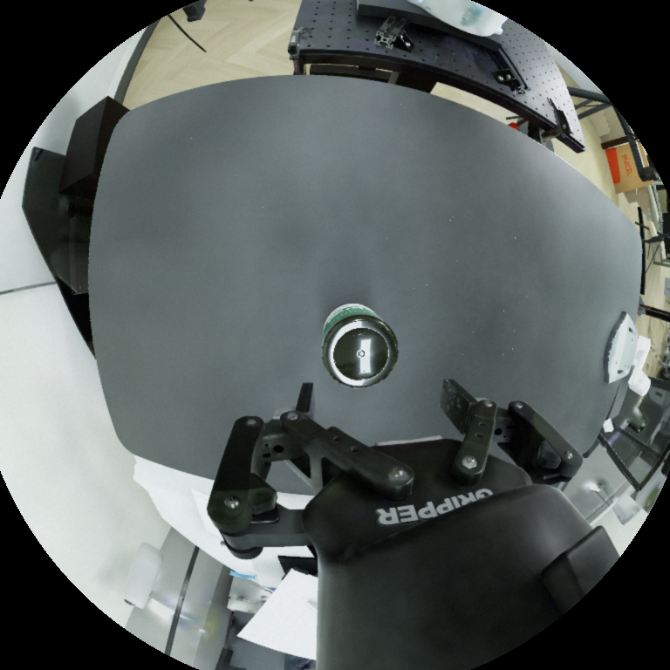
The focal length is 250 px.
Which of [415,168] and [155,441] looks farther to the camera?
[155,441]

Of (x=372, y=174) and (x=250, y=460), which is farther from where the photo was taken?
(x=372, y=174)

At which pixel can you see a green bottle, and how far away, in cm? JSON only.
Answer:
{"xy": [356, 353], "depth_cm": 20.1}

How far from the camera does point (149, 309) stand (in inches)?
11.67

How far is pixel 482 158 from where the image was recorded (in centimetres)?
25.4

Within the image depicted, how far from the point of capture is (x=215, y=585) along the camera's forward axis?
80.6 cm

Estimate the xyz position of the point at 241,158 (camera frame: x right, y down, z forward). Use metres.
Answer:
(-0.122, -0.230, 0.252)

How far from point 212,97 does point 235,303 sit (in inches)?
13.04

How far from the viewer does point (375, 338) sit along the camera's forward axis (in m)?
0.20

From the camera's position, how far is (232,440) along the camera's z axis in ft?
0.29

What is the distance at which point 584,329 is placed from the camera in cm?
32.5

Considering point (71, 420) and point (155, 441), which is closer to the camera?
point (155, 441)

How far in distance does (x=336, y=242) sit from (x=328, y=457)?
0.840 feet

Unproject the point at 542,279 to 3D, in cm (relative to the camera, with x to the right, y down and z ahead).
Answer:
(33.7, -9.0, 30.0)

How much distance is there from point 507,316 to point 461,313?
86 millimetres

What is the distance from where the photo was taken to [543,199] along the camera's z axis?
0.873 feet

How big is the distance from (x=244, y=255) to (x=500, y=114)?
1.63 meters

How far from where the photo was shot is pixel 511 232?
28.2 cm
